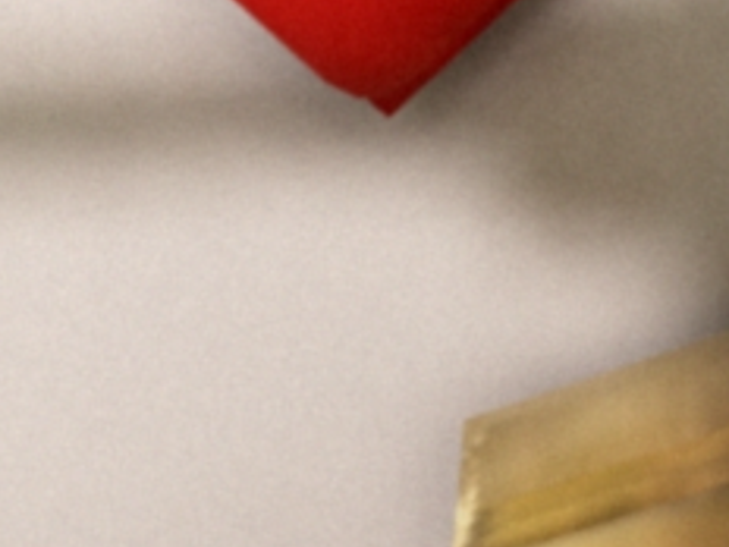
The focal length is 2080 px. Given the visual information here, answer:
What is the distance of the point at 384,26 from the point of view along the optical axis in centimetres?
11.6

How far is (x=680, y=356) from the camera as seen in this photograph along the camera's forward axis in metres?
0.13

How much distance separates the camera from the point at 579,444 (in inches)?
5.10

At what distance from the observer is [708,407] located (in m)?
0.13

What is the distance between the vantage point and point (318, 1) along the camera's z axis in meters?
0.12

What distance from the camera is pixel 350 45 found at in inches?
4.59

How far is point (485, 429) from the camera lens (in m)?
0.14

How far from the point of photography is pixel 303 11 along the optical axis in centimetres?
11.6
